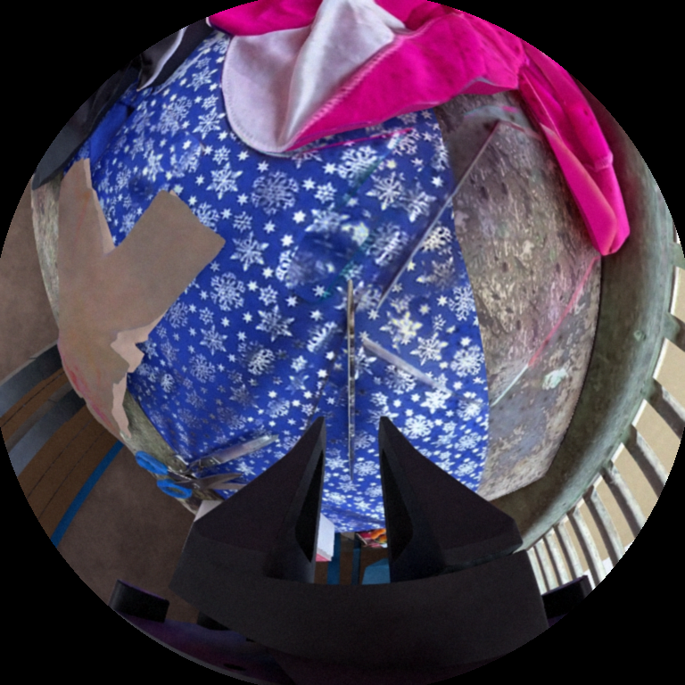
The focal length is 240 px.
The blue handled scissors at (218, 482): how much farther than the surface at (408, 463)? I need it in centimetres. Depth difference is 15.3 centimetres.
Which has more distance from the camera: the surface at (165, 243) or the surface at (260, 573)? the surface at (165, 243)
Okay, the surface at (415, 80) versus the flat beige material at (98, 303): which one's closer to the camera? The surface at (415, 80) is nearer.
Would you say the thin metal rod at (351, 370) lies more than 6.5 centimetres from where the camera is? yep
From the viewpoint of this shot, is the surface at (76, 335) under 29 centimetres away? yep
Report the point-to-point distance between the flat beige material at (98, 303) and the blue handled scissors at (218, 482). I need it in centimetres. Estimated: 21.7 centimetres.
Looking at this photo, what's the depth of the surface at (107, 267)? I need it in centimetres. Around 12.2 centimetres.
